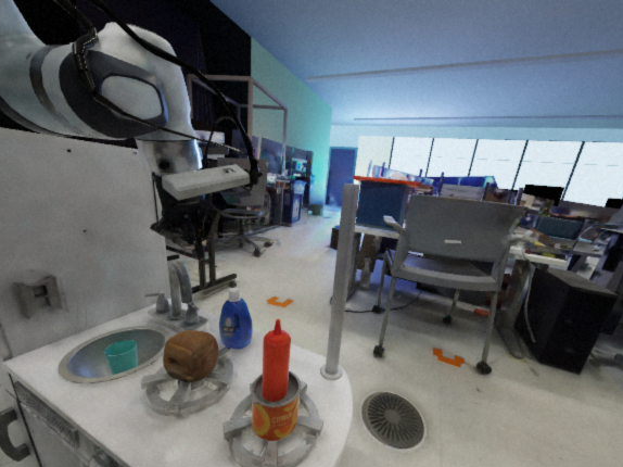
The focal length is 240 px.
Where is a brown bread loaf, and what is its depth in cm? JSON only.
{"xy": [189, 362], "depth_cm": 37.1}
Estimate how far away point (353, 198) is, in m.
0.374
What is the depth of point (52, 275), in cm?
45.5
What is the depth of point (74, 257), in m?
0.478
